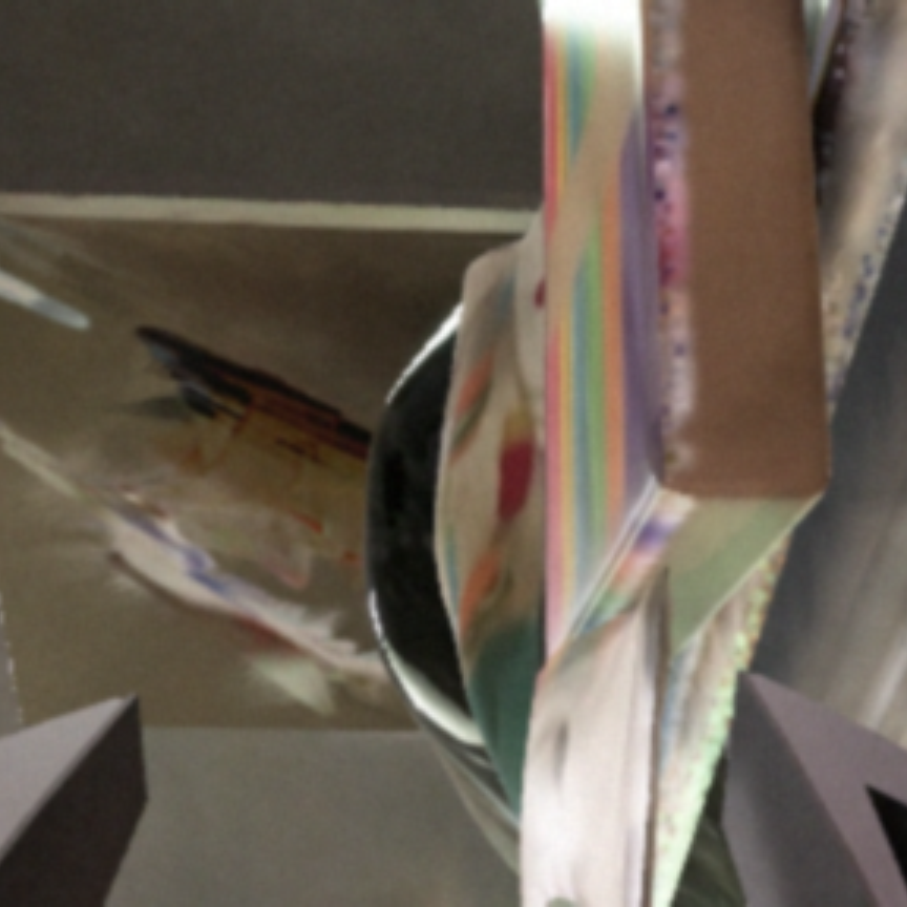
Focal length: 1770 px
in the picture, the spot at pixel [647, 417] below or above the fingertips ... above
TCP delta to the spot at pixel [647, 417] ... 21 mm to the right, 6 mm up, 47 mm forward
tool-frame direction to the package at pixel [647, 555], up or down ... down
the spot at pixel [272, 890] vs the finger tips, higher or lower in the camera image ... lower
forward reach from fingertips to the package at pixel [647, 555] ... 55 mm
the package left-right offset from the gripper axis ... 23 mm to the right
